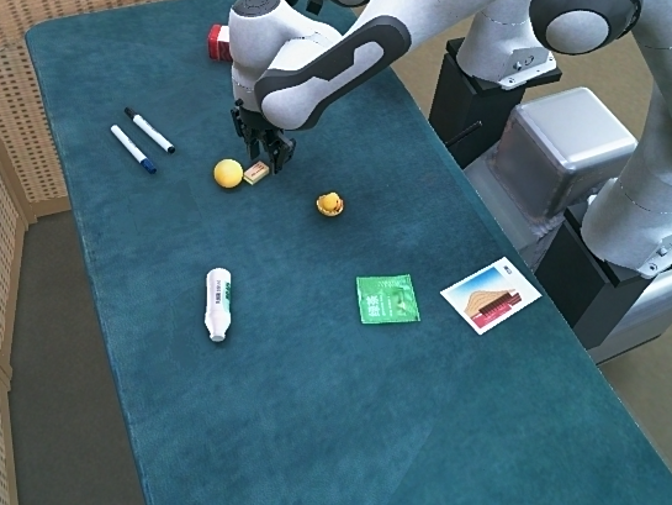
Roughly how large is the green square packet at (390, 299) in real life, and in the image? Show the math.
Real size: about 9.3 cm
Edges: (358, 301), (414, 298)
Size in pixels = sqrt((414 - 358)^2 + (301 - 298)^2) = 56 px
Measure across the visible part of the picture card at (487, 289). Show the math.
Real size: about 9.4 cm
Edges: (477, 272), (506, 318)
Size in pixels = sqrt((506 - 477)^2 + (318 - 272)^2) = 54 px
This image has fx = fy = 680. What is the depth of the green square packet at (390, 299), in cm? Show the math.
Distance = focal length * real size / size in pixels = 680 * 9.3 / 56 = 112.9 cm
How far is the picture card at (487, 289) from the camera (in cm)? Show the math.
Distance = focal length * real size / size in pixels = 680 * 9.4 / 54 = 118.4 cm
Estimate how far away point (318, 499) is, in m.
0.92
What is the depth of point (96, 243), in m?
1.13
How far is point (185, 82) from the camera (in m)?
1.39
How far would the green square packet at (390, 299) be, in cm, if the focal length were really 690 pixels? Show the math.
Distance = focal length * real size / size in pixels = 690 * 9.3 / 56 = 114.6 cm
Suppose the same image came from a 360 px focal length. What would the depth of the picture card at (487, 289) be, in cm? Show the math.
Distance = focal length * real size / size in pixels = 360 * 9.4 / 54 = 62.7 cm
